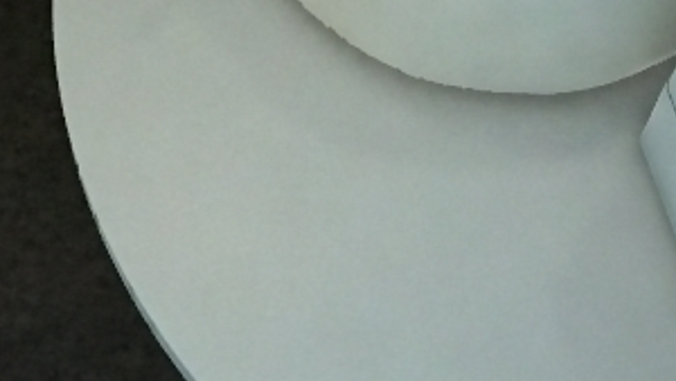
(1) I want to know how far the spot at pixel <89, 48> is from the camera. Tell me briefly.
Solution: Somewhere near 109 cm.
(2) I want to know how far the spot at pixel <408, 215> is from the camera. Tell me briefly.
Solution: Somewhere near 103 cm.
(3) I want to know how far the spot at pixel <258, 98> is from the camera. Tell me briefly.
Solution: Somewhere near 107 cm.
